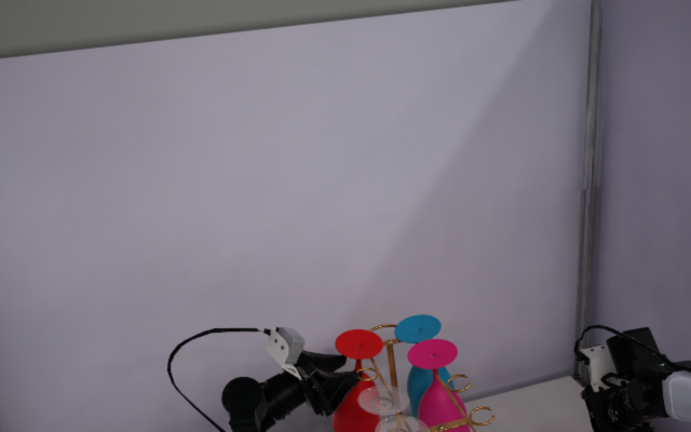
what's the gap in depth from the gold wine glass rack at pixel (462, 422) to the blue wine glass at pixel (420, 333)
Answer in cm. 20.6 cm
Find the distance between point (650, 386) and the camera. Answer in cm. 94.7 cm
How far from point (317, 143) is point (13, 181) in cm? 51.1 cm
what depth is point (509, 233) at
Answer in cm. 150.8 cm
